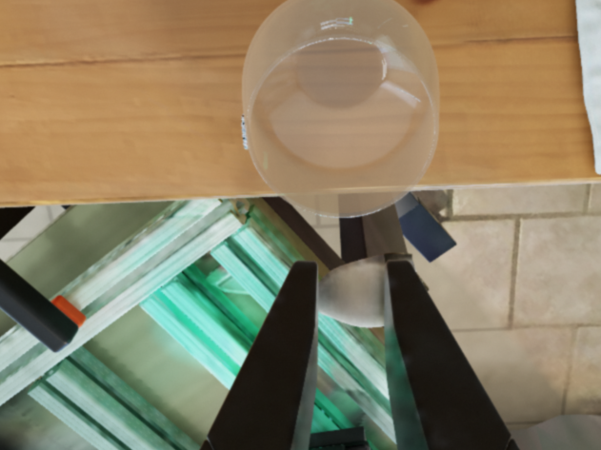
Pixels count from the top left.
Query: What distance along the pointing axis separates the jaws from the clear stemless glass at 374,142, in cm?
Result: ~16.0 centimetres
Query: gripper has to go left to reach the clear stemless glass at 374,142?
Result: No
